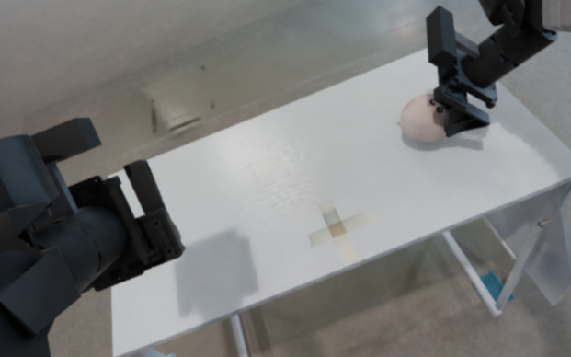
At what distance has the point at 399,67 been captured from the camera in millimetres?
857

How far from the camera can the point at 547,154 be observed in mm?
663

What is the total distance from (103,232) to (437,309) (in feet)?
3.871

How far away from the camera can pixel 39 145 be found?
0.322 meters

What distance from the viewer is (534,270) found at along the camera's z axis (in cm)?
91.7

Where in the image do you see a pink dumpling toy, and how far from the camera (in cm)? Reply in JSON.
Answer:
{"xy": [429, 126], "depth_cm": 65.3}

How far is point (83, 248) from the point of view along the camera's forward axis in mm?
293

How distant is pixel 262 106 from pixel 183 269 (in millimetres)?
1384

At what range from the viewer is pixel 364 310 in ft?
4.314

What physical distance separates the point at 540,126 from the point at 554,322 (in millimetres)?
771

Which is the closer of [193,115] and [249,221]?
[249,221]

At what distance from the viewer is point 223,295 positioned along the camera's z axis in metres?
0.653

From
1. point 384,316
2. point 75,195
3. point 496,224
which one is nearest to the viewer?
point 75,195

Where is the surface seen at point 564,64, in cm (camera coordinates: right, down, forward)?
(116.0, -47.3, 169.5)

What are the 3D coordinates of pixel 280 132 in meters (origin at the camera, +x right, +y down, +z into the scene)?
(-0.009, -0.095, 0.831)

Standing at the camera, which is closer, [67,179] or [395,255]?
[395,255]

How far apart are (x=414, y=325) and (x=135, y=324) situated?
900mm

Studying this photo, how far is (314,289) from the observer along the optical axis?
139.5cm
